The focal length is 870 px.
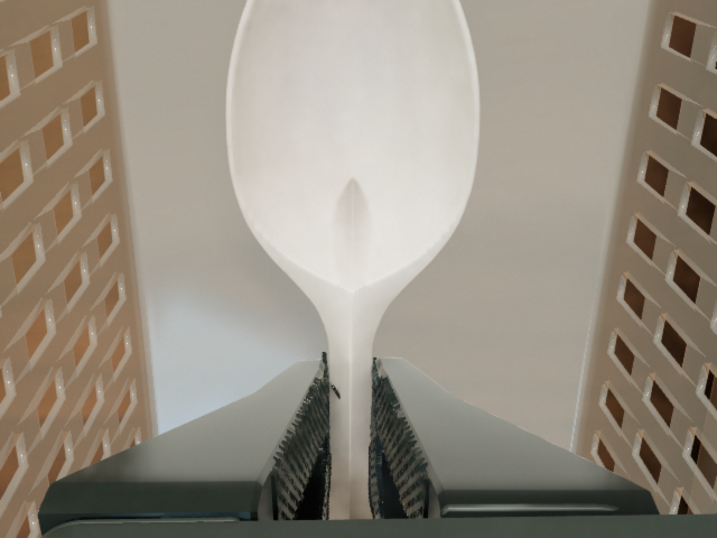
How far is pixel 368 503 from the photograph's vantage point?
0.164 m

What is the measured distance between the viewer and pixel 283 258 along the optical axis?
139 mm

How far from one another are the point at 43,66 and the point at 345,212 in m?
0.075

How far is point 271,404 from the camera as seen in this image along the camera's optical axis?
0.115 metres

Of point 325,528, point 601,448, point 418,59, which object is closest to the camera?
point 325,528

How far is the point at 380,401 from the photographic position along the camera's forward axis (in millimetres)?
135

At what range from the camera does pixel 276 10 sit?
12.0 centimetres

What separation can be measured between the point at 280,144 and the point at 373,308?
0.031 metres

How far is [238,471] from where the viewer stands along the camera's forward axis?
0.281 ft

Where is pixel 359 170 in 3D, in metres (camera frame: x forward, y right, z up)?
(0.141, 0.000, 0.016)

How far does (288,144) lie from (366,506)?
0.071 m

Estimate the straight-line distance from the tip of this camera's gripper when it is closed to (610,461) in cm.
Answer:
9.2

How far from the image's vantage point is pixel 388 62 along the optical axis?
0.423 feet

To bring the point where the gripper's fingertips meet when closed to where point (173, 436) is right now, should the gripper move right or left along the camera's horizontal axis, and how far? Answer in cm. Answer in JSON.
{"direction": "left", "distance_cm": 2.0}

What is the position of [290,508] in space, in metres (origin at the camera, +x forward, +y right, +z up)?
(0.099, -0.008, -0.027)

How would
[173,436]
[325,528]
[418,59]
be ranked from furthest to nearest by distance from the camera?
[418,59] → [173,436] → [325,528]

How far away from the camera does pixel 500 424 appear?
0.106m

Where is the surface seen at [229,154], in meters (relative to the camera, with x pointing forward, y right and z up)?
(0.129, -0.019, 0.017)

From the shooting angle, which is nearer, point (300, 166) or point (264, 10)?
point (264, 10)

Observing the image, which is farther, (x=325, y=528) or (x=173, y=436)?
(x=173, y=436)

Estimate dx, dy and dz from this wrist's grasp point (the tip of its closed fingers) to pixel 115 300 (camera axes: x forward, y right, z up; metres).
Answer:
(0.038, -0.054, 0.014)

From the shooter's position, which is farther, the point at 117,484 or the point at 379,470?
the point at 379,470

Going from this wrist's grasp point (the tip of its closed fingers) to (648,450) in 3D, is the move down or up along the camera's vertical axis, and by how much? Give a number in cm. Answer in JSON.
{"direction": "down", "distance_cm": 2.4}

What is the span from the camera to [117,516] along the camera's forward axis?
8.0 centimetres

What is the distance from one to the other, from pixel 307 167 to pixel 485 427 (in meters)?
0.055

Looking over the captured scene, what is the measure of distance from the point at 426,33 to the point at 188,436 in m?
0.065
